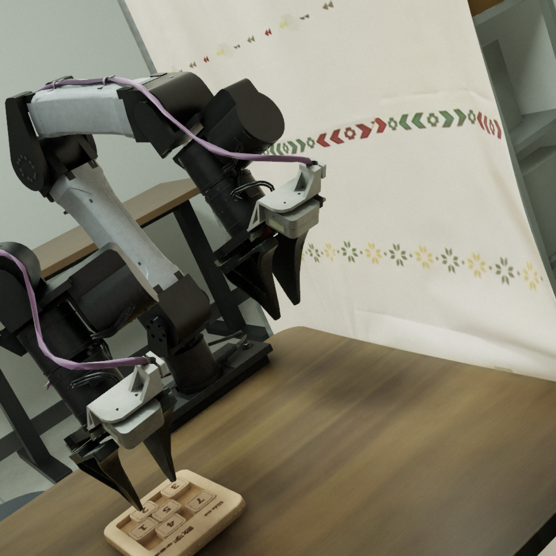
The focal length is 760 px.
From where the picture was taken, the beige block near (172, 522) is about 76 cm away.
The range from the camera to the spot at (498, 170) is 70 cm.
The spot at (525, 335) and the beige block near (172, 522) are 40 cm apart.
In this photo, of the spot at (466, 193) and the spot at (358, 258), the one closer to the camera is the spot at (466, 193).
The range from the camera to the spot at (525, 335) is 75 cm.
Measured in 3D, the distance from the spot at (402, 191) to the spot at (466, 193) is 9 cm.
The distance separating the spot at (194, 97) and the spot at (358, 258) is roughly 29 cm.
